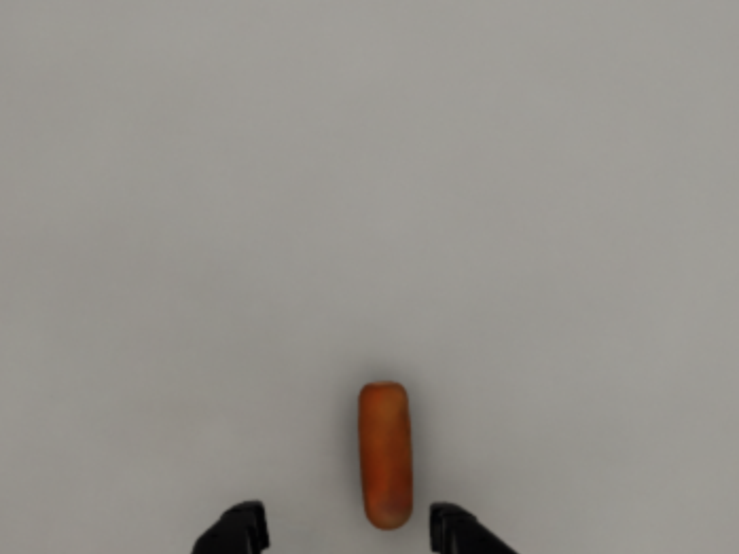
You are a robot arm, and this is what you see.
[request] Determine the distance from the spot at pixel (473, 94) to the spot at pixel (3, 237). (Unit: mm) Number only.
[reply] 166
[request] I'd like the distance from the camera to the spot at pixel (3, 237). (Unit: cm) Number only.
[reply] 14.2
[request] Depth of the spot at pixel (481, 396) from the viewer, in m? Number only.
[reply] 0.148
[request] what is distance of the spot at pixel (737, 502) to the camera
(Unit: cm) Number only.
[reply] 15.2
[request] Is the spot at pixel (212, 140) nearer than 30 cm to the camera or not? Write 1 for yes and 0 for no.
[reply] 1
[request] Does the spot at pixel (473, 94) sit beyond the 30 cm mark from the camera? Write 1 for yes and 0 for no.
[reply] 0
